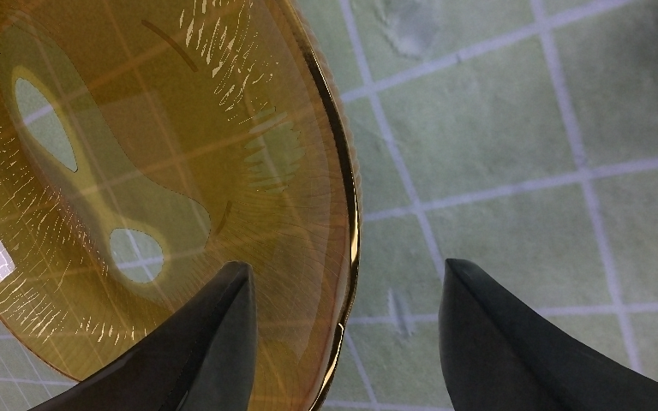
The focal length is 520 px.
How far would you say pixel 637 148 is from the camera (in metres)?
0.13

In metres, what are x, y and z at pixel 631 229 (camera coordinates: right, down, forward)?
(0.077, 0.006, 0.134)

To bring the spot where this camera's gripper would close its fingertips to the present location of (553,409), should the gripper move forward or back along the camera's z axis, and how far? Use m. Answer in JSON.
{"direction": "back", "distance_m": 0.056}

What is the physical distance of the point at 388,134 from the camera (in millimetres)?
153

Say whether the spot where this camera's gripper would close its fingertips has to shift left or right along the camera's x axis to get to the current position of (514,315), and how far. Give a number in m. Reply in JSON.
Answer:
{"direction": "right", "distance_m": 0.027}

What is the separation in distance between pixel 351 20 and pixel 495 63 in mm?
42

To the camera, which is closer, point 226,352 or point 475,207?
point 226,352

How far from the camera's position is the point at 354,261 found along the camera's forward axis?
5.15 inches

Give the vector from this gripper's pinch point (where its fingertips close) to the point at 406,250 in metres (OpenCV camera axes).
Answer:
(0.021, -0.006, 0.051)

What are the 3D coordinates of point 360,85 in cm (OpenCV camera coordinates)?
(0.9, -3.5, 15.2)

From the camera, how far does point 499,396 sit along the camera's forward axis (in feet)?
0.28

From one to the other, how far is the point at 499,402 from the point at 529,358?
14mm

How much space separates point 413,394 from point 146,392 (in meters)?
0.15

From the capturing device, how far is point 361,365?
0.20 meters

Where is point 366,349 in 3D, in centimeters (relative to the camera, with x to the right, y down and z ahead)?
(1.4, 5.5, 19.9)

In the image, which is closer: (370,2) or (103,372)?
(103,372)

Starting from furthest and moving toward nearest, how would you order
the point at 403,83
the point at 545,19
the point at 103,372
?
1. the point at 403,83
2. the point at 545,19
3. the point at 103,372

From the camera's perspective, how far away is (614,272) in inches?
5.52

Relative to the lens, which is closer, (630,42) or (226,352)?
(226,352)

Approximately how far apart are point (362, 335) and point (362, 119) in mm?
85

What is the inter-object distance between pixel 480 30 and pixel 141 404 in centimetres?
11.3

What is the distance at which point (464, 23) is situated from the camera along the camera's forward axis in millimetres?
131

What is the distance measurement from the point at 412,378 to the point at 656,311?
0.09m

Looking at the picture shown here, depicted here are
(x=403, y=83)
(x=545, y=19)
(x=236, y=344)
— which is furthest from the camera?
(x=403, y=83)

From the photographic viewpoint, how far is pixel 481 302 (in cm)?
9.3

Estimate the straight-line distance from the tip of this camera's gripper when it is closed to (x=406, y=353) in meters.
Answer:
0.08

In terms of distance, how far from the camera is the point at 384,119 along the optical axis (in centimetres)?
15.2
